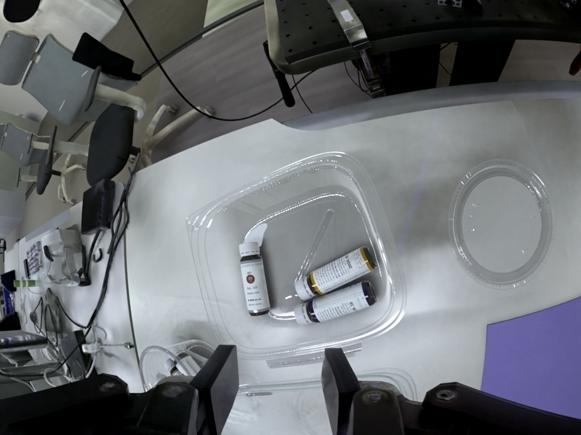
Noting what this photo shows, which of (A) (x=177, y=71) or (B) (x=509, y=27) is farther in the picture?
(A) (x=177, y=71)

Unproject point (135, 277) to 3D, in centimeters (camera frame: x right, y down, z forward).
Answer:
(-26.4, 10.3, 37.8)

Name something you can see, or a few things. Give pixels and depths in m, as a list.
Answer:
- clear plastic spoon [289, 306]: 0.263 m
- bottle [332, 276]: 0.227 m
- clear lid [502, 210]: 0.190 m
- power brick [93, 204]: 0.421 m

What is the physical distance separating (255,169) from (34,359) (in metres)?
1.84

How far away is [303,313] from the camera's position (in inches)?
9.25

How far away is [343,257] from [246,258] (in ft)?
0.33

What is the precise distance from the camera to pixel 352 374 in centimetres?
7.0

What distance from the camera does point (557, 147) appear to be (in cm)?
16.5

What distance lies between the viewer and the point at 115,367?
1.313ft

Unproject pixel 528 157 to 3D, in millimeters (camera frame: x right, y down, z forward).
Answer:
(245, -62, 181)

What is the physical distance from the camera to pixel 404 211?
9.14 inches

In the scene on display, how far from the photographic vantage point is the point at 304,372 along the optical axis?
9.91 inches

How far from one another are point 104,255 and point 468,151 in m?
0.62

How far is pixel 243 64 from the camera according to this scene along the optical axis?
1.28 m

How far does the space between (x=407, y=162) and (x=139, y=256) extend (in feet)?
1.35

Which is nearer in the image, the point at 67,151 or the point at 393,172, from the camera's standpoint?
the point at 393,172

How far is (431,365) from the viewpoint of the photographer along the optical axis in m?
0.20

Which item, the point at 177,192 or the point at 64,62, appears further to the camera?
the point at 64,62
